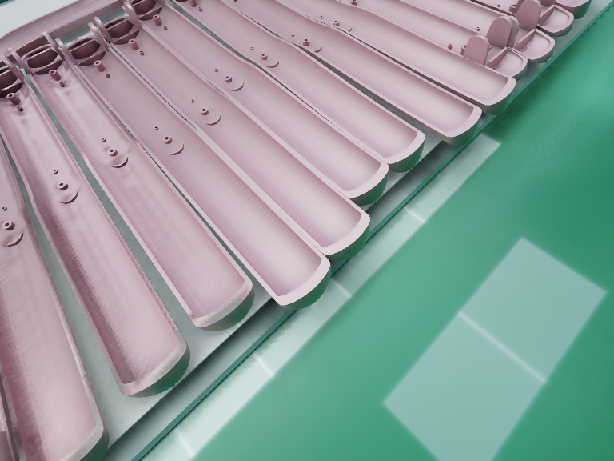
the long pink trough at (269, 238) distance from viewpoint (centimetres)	17.3
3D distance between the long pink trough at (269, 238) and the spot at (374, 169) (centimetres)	6.6
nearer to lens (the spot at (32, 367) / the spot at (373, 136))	spot at (32, 367)
